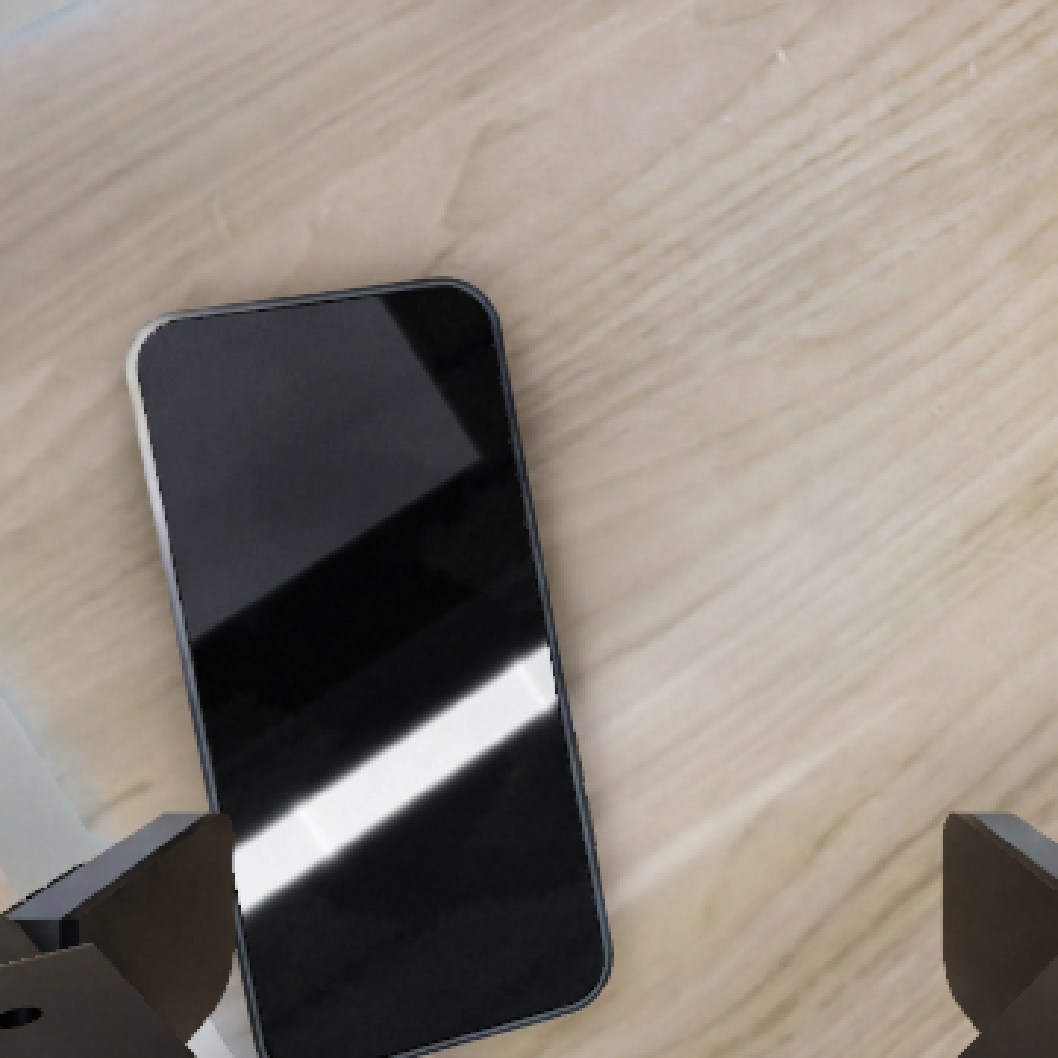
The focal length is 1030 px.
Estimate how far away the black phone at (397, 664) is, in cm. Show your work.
Real size ≈ 7.8 cm
Opposite edges: (188, 703), (557, 635)
Apparent size = √((557 − 188)² + (703 − 635)²) = 375 px
Depth = focal length × real size ÷ apparent size = 1030 × 7.8 ÷ 375 = 21.4 cm
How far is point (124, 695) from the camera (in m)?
0.223
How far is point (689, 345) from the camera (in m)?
0.252
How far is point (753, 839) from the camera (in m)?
0.250
